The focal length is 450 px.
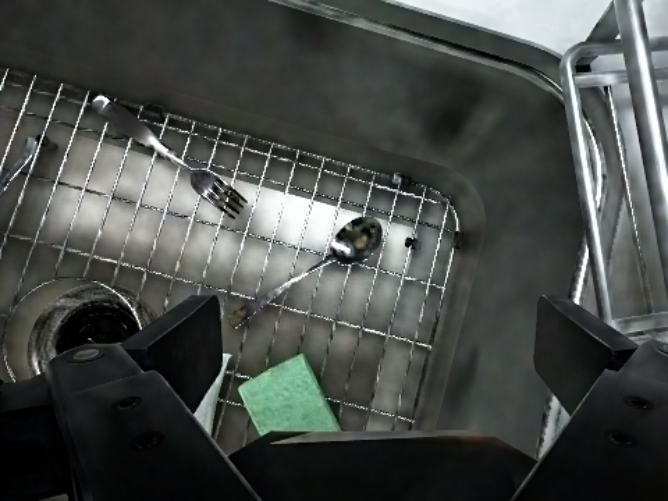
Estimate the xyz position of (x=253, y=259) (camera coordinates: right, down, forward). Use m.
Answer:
(-0.082, 0.009, 0.480)

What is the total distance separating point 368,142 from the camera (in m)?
0.434

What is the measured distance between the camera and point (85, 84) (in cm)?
48.0

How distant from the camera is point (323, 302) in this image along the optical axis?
1.551 ft

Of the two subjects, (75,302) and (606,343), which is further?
(75,302)

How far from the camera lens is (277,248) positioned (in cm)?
47.9

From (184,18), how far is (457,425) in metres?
0.372

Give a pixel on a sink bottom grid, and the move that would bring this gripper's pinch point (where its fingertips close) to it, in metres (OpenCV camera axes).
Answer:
[409, 244], offset (0.064, -0.025, 0.317)

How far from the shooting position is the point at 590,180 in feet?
0.696

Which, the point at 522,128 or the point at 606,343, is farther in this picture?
the point at 522,128

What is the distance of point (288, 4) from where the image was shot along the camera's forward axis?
27.9 cm

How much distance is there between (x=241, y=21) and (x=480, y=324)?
0.293 m

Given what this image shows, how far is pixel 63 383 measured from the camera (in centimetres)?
7.1

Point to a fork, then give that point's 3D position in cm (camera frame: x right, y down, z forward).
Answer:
[112,110], at (-21.8, -13.9, 47.0)

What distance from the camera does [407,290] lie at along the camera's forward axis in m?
0.469

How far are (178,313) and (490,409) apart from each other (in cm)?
27.4

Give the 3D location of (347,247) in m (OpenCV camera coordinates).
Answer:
(0.014, -0.003, 0.454)

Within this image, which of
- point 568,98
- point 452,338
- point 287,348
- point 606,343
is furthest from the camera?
point 287,348

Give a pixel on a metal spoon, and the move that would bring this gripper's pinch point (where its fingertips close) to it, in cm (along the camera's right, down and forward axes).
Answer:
(358, 245), offset (1.2, -2.3, 31.6)

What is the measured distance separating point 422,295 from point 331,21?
28.0 cm
